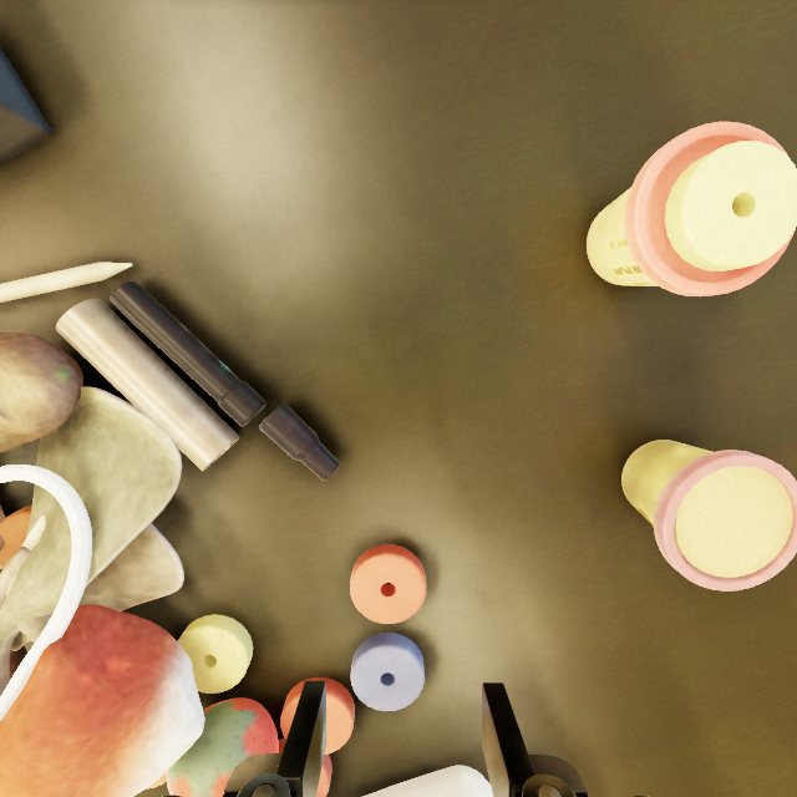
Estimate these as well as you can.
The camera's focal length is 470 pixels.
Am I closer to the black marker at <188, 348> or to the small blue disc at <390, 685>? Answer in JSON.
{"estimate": "small blue disc"}
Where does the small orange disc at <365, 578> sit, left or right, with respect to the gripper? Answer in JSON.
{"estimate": "left"}
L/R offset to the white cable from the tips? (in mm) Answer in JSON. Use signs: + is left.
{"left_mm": 129}
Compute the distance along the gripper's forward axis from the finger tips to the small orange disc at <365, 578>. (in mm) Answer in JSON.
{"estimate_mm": 71}
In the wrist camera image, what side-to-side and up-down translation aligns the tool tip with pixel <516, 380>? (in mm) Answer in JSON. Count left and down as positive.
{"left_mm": -54, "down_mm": -105}
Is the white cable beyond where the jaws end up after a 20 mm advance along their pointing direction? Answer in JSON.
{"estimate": true}
